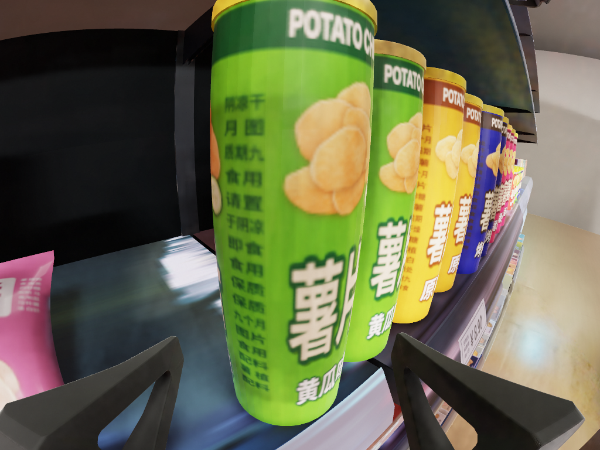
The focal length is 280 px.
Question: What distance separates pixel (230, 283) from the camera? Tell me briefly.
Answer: The camera is 11 cm from pixel (230, 283).

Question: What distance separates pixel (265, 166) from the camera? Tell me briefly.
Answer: The camera is 9 cm from pixel (265, 166).

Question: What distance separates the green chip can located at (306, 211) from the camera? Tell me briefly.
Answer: The camera is 9 cm from the green chip can located at (306, 211).

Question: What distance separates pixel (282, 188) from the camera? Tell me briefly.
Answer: The camera is 9 cm from pixel (282, 188).

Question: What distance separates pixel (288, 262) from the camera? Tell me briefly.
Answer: The camera is 10 cm from pixel (288, 262).

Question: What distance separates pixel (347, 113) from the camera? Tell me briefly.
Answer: The camera is 9 cm from pixel (347, 113).

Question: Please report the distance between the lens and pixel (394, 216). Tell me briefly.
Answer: The camera is 15 cm from pixel (394, 216).

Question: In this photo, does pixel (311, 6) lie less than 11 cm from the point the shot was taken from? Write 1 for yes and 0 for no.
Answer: 1

